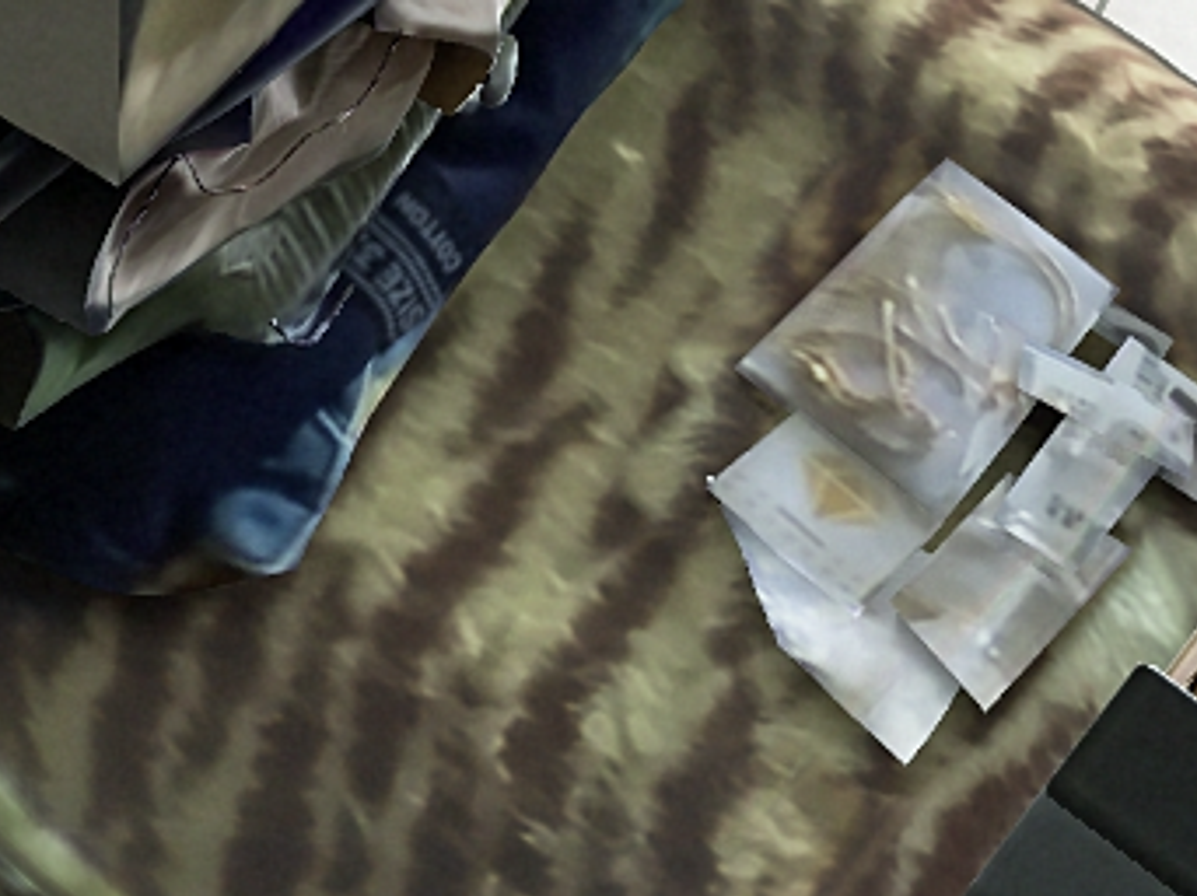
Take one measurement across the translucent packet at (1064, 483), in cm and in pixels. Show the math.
True span ≈ 2.2 cm
Endpoints: (1032, 459), (1114, 521)
Span in the image = √((1114 − 1032)² + (521 − 459)²) = 103 px
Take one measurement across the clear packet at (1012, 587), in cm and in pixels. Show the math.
True span ≈ 3.1 cm
Endpoints: (952, 532), (1058, 629)
Span in the image = √((1058 − 952)² + (629 − 532)²) = 144 px
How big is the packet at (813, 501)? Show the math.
True span ≈ 4.0 cm
Endpoints: (749, 449), (899, 570)
Span in the image = √((899 − 749)² + (570 − 449)²) = 193 px
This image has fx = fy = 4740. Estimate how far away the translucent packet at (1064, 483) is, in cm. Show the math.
Distance = focal length × true span / span in the image = 4740 × 2.2 / 103 = 101.2 cm
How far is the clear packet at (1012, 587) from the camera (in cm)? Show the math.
Distance = focal length × true span / span in the image = 4740 × 3.1 / 144 = 102.0 cm
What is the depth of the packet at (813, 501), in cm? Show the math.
Distance = focal length × true span / span in the image = 4740 × 4.0 / 193 = 98.2 cm
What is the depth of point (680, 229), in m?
1.023
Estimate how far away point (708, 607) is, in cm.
97.7
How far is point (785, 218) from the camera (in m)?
1.036
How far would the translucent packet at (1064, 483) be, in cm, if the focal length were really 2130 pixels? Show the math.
Distance = focal length × true span / span in the image = 2130 × 2.2 / 103 = 45.5 cm
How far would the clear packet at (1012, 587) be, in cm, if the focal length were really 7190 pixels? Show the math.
Distance = focal length × true span / span in the image = 7190 × 3.1 / 144 = 154.8 cm
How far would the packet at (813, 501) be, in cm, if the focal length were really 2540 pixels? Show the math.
Distance = focal length × true span / span in the image = 2540 × 4.0 / 193 = 52.6 cm
